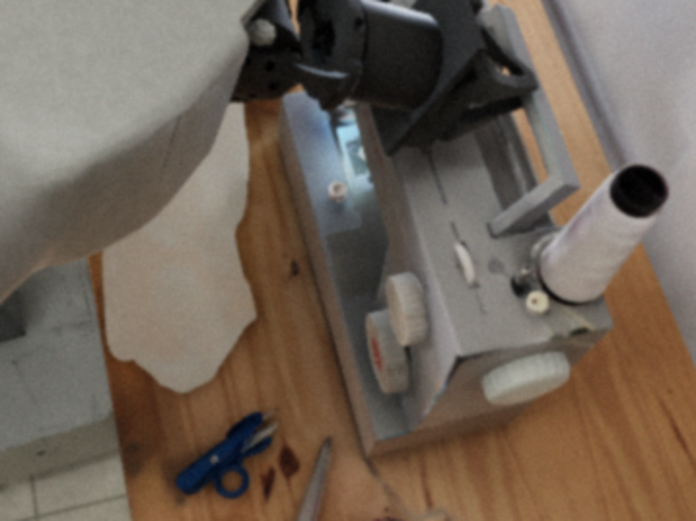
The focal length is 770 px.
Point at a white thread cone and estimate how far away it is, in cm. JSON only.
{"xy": [586, 271], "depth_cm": 49.1}
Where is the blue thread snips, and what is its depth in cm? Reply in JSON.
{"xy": [197, 473], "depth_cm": 74.1}
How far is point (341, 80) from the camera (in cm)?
41.1
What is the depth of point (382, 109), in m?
0.505
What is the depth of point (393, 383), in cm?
64.8
